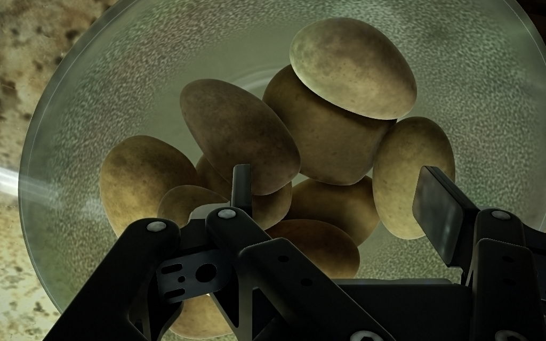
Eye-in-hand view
To touch the potato @ (237, 116), the robot must shift its gripper 3.9 cm left, 0.6 cm up and 7.1 cm forward.
To touch the point at (39, 81), the robot must shift its gripper 16.7 cm left, 1.5 cm up and 12.6 cm forward.
The lateral shift required before the jaws line up with the point at (132, 146) is 9.6 cm left.
With respect to the gripper tips, the lateral displacement of the point at (273, 138) is 2.0 cm left.
Along the gripper's pointing direction, the point at (273, 138) lies ahead of the fingertips by 6.6 cm.
